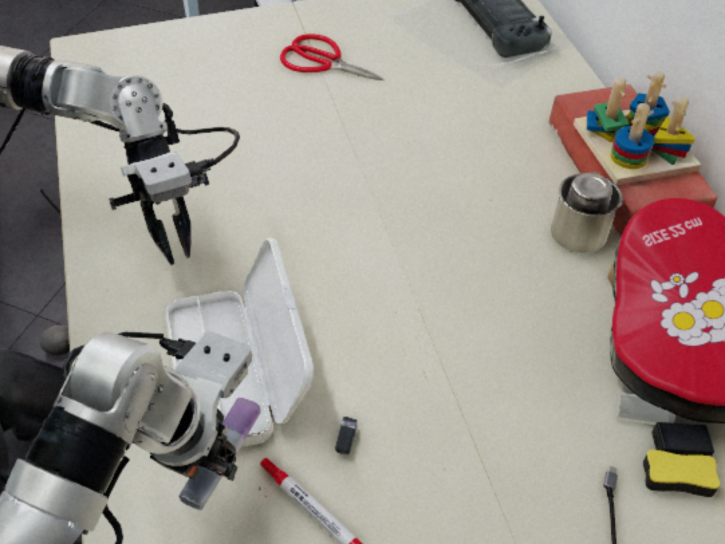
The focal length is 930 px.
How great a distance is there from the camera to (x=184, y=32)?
1467mm

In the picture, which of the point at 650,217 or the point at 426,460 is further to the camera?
the point at 650,217

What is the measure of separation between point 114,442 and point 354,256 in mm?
553

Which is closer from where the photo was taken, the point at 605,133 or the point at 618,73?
the point at 605,133

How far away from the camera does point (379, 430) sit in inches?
38.28

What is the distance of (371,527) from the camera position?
898 millimetres

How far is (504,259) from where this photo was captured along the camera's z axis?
3.762 feet

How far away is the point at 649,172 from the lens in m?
1.170

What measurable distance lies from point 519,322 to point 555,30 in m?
0.624

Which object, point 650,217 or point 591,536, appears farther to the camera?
point 650,217

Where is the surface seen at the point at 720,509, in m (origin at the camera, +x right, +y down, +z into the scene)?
(0.346, 0.230, 0.927)

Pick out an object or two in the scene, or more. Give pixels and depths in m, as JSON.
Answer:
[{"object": "yellow black block", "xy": [704, 468], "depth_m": 0.936}, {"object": "red scissors", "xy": [371, 75], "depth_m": 1.393}, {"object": "clear plastic bag", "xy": [471, 44], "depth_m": 1.460}]

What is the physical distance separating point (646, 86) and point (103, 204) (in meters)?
0.763

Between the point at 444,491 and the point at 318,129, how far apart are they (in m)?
0.584

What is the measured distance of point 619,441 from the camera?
97.5 centimetres

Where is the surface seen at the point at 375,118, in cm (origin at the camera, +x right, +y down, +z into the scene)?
(1.9, -22.0, 132.9)

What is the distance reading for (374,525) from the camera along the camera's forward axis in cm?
89.9

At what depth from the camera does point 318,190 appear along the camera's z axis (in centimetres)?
122.0
